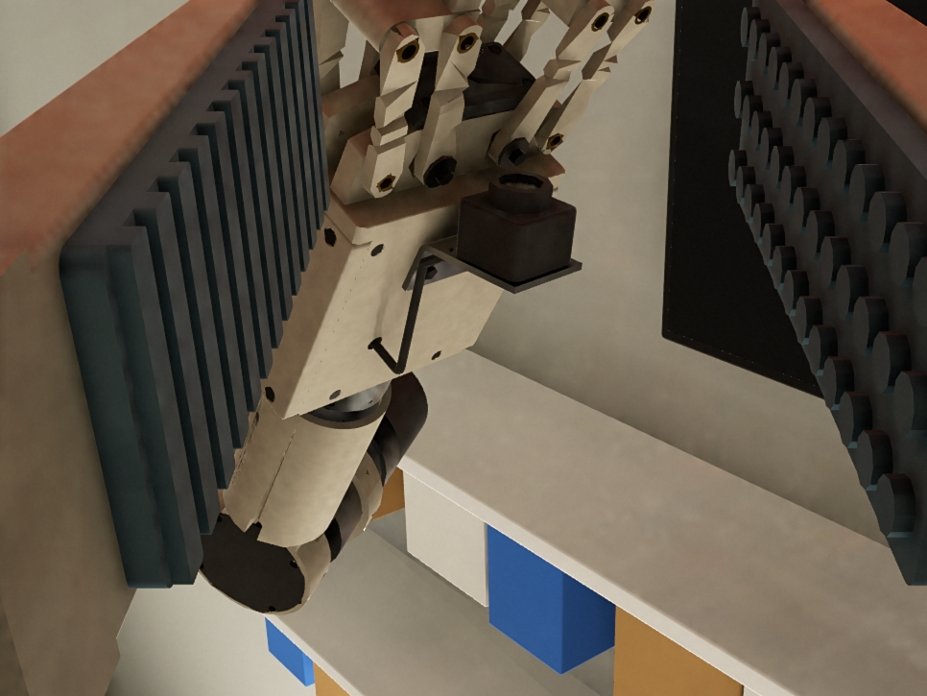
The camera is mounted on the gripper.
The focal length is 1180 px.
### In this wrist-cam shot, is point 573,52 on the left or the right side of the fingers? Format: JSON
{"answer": "right"}

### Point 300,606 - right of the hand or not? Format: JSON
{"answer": false}

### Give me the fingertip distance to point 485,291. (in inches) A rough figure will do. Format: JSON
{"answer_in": 11}

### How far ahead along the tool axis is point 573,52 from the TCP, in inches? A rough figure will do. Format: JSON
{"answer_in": 8}

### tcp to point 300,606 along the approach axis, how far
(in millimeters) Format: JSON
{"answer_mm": 262}

